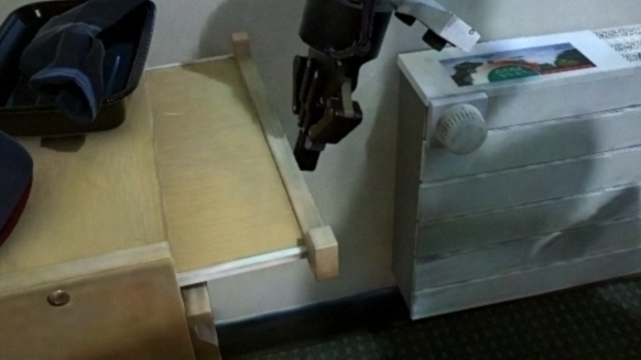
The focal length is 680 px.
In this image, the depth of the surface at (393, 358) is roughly 129 centimetres.
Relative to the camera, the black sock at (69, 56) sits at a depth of 54 centimetres.
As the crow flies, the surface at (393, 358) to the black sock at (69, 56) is 94 centimetres.
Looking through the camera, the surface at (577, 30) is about 102 centimetres away.
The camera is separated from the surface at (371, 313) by 131 centimetres.
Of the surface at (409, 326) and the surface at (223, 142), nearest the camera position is the surface at (223, 142).
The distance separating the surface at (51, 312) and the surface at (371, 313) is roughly 90 centimetres.
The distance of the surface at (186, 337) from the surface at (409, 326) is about 89 centimetres.
